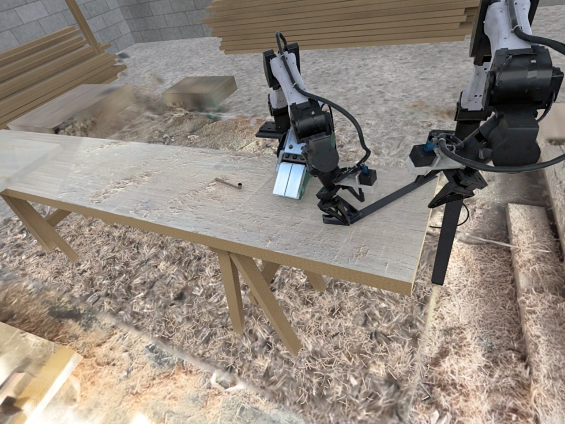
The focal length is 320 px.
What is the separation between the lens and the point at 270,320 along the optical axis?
4.098 ft

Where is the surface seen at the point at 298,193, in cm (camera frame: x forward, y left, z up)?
(87.8, -4.4, 5.0)

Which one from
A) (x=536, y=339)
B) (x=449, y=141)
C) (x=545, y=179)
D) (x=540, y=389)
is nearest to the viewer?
(x=449, y=141)

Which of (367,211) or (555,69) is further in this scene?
(367,211)

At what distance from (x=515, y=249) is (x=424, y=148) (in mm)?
1232

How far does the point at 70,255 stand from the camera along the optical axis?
1952mm

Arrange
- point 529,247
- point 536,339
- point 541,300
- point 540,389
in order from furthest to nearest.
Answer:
point 529,247
point 541,300
point 536,339
point 540,389

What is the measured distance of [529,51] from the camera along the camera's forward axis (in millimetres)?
476

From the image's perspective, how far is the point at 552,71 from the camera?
1.498ft

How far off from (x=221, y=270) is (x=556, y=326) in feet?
4.040

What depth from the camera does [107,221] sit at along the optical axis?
213.4cm

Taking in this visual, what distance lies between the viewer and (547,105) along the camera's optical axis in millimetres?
471

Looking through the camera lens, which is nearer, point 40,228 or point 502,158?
point 502,158

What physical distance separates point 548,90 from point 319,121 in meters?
0.397

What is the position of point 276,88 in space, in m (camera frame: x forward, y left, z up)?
(0.935, 0.018, 0.355)

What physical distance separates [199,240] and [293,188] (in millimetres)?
320

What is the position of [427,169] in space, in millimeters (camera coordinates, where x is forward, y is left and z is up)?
(554, -247, 73)

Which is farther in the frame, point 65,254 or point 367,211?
point 65,254

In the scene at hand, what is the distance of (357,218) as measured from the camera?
0.843 meters

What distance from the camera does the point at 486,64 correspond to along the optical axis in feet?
2.298

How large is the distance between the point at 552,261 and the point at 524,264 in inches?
4.25

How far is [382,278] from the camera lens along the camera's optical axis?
0.719 metres

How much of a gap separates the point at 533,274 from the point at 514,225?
0.281 meters
